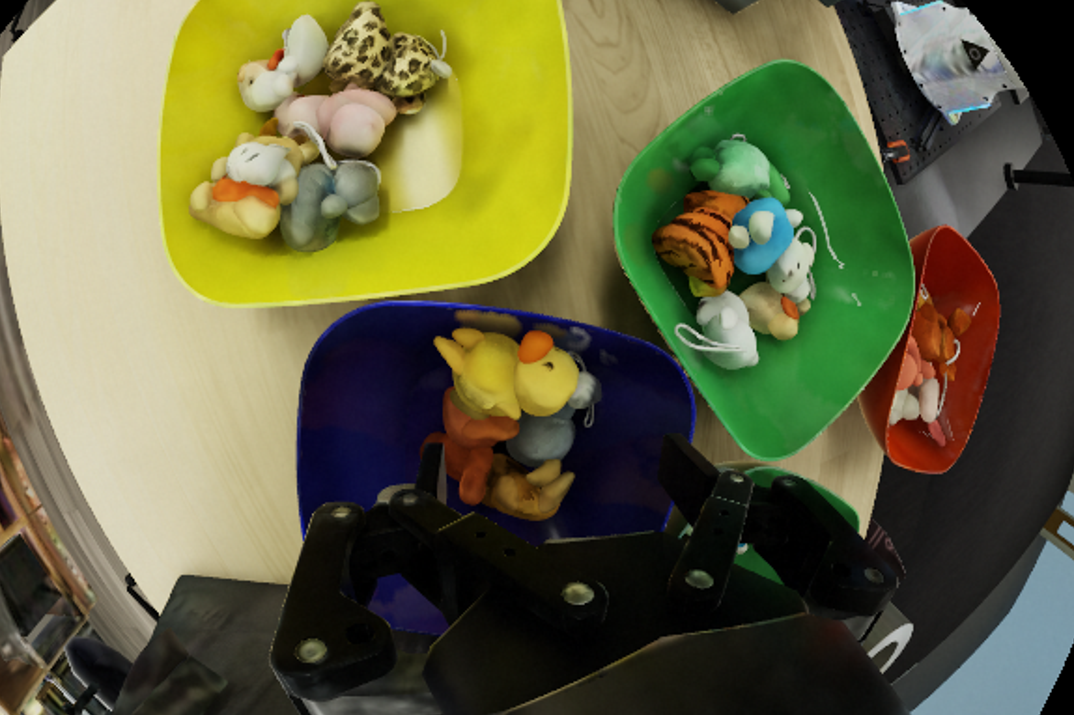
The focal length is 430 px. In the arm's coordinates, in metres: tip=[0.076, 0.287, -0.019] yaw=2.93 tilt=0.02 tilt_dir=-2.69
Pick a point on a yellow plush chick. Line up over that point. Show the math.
Yellow plush chick: at (486, 364)
Spot straight below the gripper: (535, 410)
Gap right in the picture ≈ -0.023 m
Gap up in the picture ≈ 0.024 m
Picture right, in the arm's axes = (cos(yaw), sin(yaw)) = (cos(2.93), sin(2.93)) = (-0.978, 0.210)
Picture up, in the arm's axes = (-sin(yaw), cos(yaw)) = (-0.210, -0.978)
Move = gap right × picture right + gap up × picture up = -0.023 × (-0.978, 0.210) + 0.024 × (-0.210, -0.978) = (0.017, -0.028) m
New position = tip + move = (0.076, 0.287) + (0.017, -0.028) = (0.093, 0.259) m
Distance to move = √(0.017² + (-0.028)²) = 0.033 m
Lined up before the move (within 0.02 m)? 0.033 ≥ 0.02, so no
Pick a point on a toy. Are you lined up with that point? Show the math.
Toy: at (774, 252)
Spot straight below the gripper: (535, 410)
Gap right in the picture ≈ 0.142 m
Gap up in the picture ≈ 0.090 m
Picture right, in the arm's axes = (cos(yaw), sin(yaw)) = (cos(2.93), sin(2.93)) = (-0.978, 0.210)
Picture up, in the arm's axes = (-sin(yaw), cos(yaw)) = (-0.210, -0.978)
Move = gap right × picture right + gap up × picture up = 0.142 × (-0.978, 0.210) + 0.090 × (-0.210, -0.978) = (-0.158, -0.058) m
New position = tip + move = (0.076, 0.287) + (-0.158, -0.058) = (-0.082, 0.229) m
Distance to move = √((-0.158)² + (-0.058)²) = 0.168 m
Lined up (within 0.02 m)? 0.168 ≥ 0.02, so no
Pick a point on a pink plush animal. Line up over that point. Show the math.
Pink plush animal: at (342, 112)
Spot straight below the gripper: (535, 410)
Gap right in the picture ≈ -0.095 m
Gap up in the picture ≈ 0.161 m
Picture right, in the arm's axes = (cos(yaw), sin(yaw)) = (cos(2.93), sin(2.93)) = (-0.978, 0.210)
Picture up, in the arm's axes = (-sin(yaw), cos(yaw)) = (-0.210, -0.978)
Move = gap right × picture right + gap up × picture up = -0.095 × (-0.978, 0.210) + 0.161 × (-0.210, -0.978) = (0.059, -0.177) m
New position = tip + move = (0.076, 0.287) + (0.059, -0.177) = (0.135, 0.110) m
Distance to move = √(0.059² + (-0.177)²) = 0.187 m
Lined up before the move (within 0.02 m)? 0.187 ≥ 0.02, so no
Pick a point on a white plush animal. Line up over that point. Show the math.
White plush animal: at (720, 318)
Spot straight below the gripper: (535, 410)
Gap right in the picture ≈ 0.112 m
Gap up in the picture ≈ 0.048 m
Picture right, in the arm's axes = (cos(yaw), sin(yaw)) = (cos(2.93), sin(2.93)) = (-0.978, 0.210)
Picture up, in the arm's axes = (-sin(yaw), cos(yaw)) = (-0.210, -0.978)
Move = gap right × picture right + gap up × picture up = 0.112 × (-0.978, 0.210) + 0.048 × (-0.210, -0.978) = (-0.120, -0.023) m
New position = tip + move = (0.076, 0.287) + (-0.120, -0.023) = (-0.044, 0.264) m
Distance to move = √((-0.120)² + (-0.023)²) = 0.122 m
Lined up before the move (within 0.02 m)? 0.122 ≥ 0.02, so no
